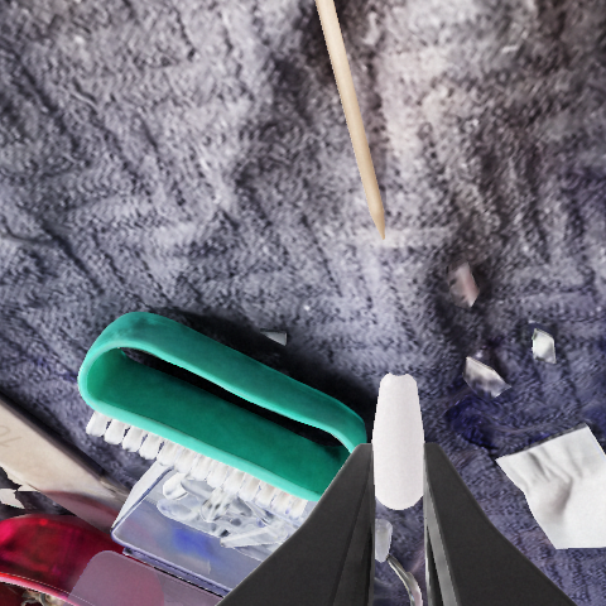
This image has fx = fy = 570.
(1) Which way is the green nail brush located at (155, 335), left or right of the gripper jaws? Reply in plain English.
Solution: With respect to the fingers, the green nail brush located at (155, 335) is located on the left.
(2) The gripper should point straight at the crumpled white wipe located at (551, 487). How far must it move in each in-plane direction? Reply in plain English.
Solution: Lining up the fingers on the crumpled white wipe located at (551, 487) means moving them 5.7 centimetres right and 7.3 centimetres down.
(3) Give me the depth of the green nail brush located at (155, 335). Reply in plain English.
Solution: From where the picture was taken, the green nail brush located at (155, 335) is about 16.9 centimetres away.
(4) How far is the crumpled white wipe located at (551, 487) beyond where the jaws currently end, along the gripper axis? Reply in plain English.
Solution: The crumpled white wipe located at (551, 487) lies ahead of the gripper tips, along the gripper axis, by 6.9 centimetres.
